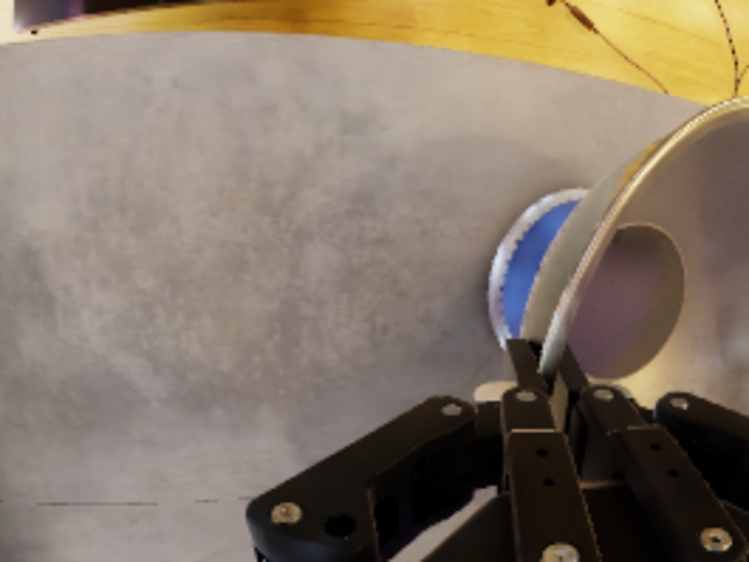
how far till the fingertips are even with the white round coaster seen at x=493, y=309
8.8 centimetres
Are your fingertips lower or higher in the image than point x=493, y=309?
lower
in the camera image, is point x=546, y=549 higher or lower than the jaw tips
lower
